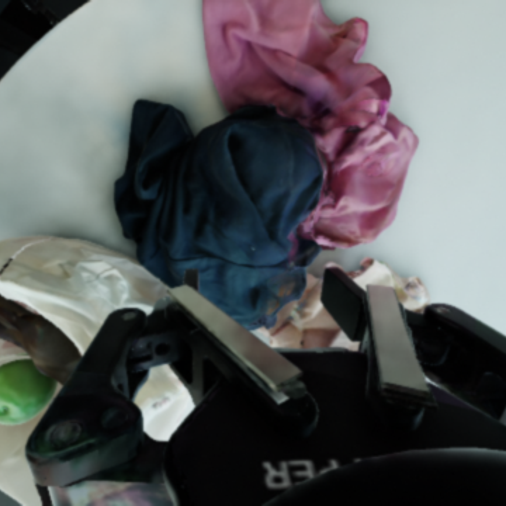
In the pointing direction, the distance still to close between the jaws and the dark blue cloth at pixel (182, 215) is 13.7 cm.
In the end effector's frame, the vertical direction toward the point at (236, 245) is down.
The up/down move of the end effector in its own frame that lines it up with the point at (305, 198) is 2.6 cm up.
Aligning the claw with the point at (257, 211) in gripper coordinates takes 2.0 cm right and 1.5 cm up.
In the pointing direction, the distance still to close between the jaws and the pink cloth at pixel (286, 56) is 17.3 cm.
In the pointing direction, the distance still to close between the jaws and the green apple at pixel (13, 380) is 13.1 cm.
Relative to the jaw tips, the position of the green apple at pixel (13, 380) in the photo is lower.
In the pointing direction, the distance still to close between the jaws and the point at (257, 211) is 11.2 cm.
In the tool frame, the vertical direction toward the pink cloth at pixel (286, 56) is up.
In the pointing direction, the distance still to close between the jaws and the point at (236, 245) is 12.6 cm.
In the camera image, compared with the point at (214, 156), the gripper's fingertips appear lower.
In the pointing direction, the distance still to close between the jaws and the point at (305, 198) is 11.6 cm.
